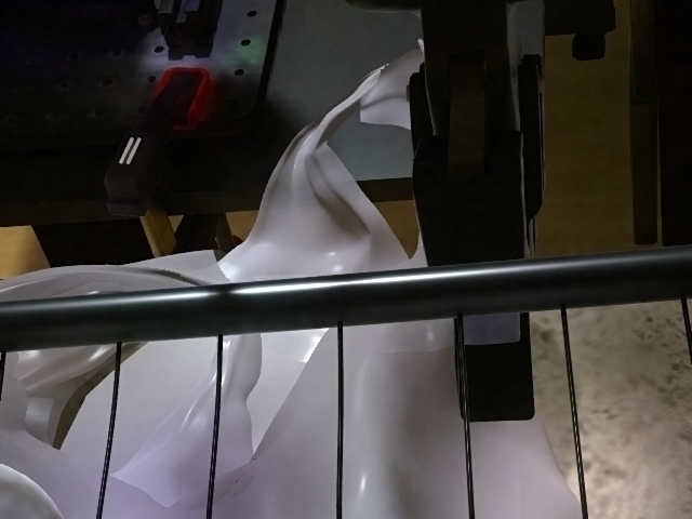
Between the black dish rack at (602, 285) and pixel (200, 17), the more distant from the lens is pixel (200, 17).
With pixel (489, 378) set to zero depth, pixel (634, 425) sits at 20 cm.
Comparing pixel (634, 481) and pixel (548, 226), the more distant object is pixel (548, 226).
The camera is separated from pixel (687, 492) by 64 cm.
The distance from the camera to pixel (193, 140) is 86 cm.
